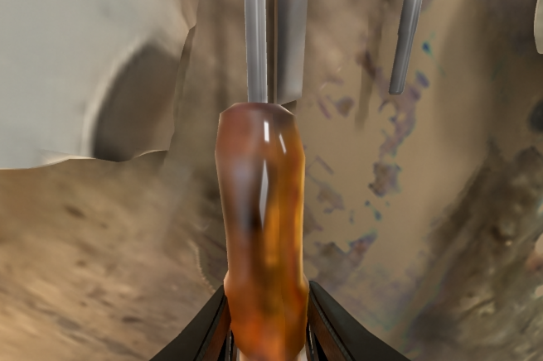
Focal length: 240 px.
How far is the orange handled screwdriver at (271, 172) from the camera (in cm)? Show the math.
Actual size ≈ 2.6 cm
Edges: (218, 176), (304, 170)
Size in pixels = sqrt((304 - 218)^2 + (176 - 170)^2) = 86 px
Depth = focal length * actual size / size in pixels = 240 * 2.6 / 86 = 7.3 cm
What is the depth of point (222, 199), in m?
0.074
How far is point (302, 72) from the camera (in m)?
0.106
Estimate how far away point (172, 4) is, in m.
0.075
